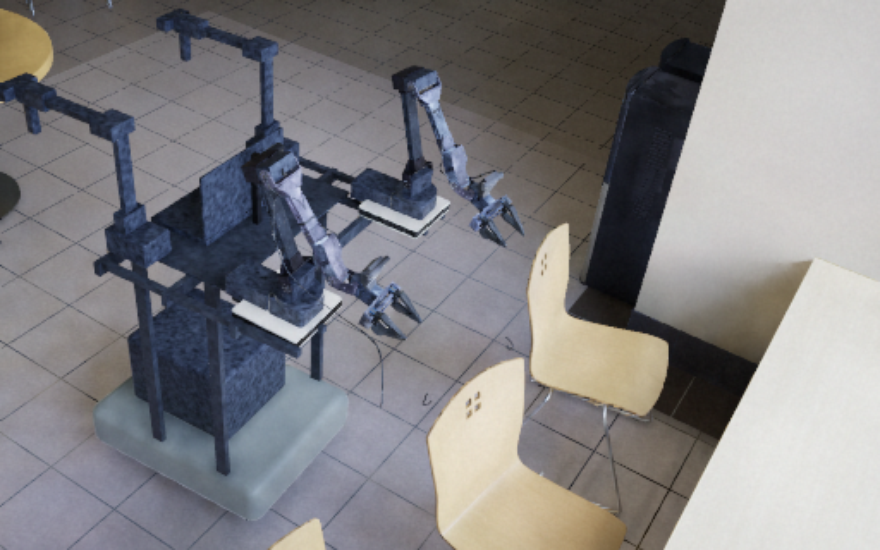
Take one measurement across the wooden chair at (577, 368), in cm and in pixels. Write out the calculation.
Actual size ≈ 48.7 cm
Opposite edges: (529, 367), (666, 372)
Apparent size = √((666 - 529)² + (372 - 367)²) = 137 px
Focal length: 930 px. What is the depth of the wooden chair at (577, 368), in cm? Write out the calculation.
Depth = focal length × actual size / apparent size = 930 × 48.7 / 137 = 330.6 cm
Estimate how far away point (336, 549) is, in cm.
302.7
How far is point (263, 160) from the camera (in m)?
2.14
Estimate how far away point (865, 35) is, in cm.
284.4
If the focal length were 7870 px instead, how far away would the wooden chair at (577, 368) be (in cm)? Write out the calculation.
Depth = focal length × actual size / apparent size = 7870 × 48.7 / 137 = 2797.6 cm
